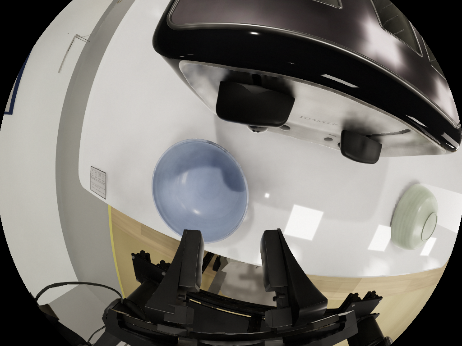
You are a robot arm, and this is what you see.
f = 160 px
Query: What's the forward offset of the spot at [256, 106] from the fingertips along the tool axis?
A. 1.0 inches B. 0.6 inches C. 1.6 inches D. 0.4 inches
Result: C
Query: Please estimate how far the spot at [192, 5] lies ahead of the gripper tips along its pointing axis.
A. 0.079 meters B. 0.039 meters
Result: B
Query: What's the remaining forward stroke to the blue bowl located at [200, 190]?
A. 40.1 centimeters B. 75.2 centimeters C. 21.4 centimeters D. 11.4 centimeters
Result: D
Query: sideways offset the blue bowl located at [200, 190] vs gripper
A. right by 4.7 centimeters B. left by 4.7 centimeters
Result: B
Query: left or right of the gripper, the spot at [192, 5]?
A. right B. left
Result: B
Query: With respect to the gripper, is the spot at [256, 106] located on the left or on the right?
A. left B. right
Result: B
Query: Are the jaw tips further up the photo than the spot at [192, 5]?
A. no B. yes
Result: A
